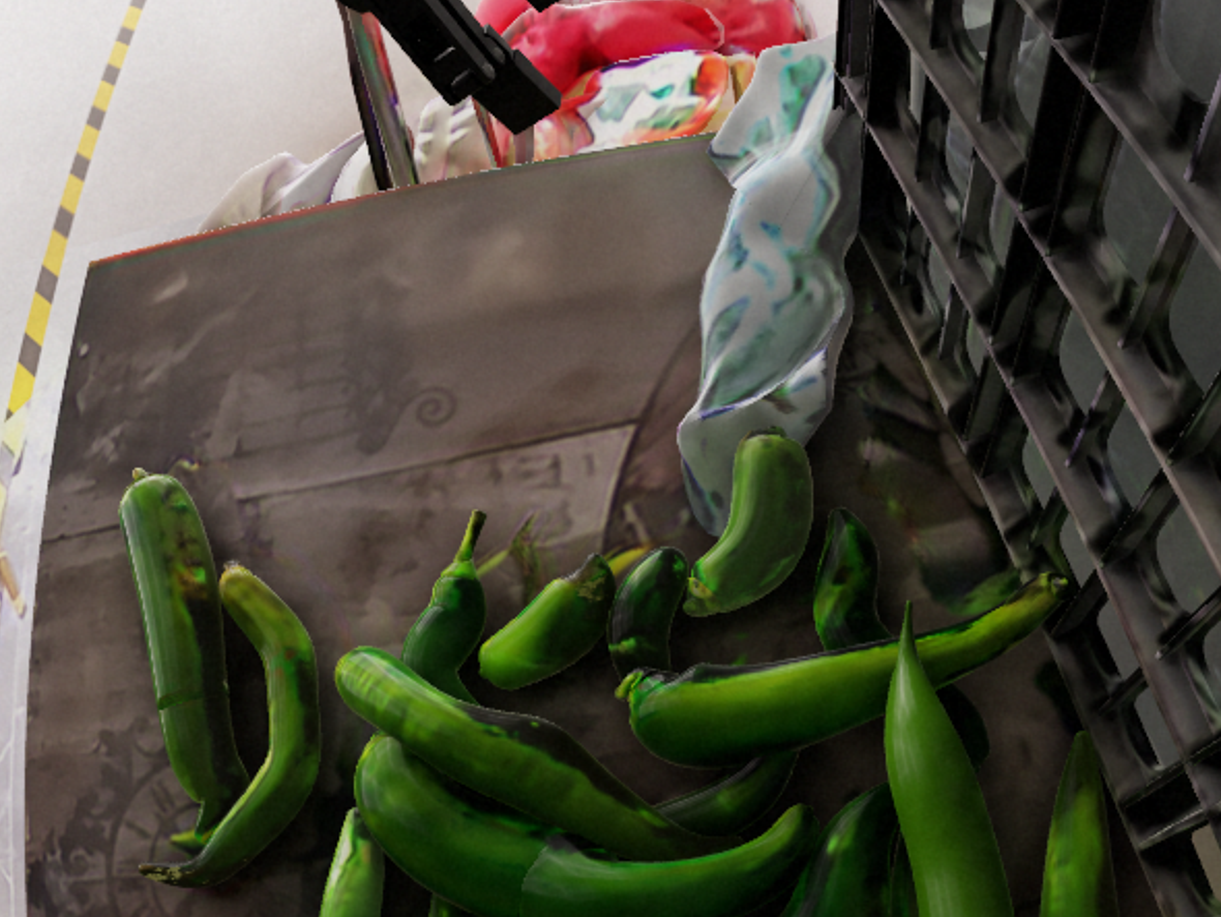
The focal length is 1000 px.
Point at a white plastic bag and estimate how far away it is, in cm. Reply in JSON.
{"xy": [768, 315], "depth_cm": 35.8}
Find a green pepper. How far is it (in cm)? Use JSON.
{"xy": [743, 570], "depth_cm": 29.6}
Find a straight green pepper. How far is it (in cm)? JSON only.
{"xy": [181, 632], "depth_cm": 27.2}
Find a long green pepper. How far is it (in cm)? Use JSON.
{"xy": [973, 913], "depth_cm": 22.1}
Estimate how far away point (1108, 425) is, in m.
0.242
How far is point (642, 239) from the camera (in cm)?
40.4
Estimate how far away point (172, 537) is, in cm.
29.1
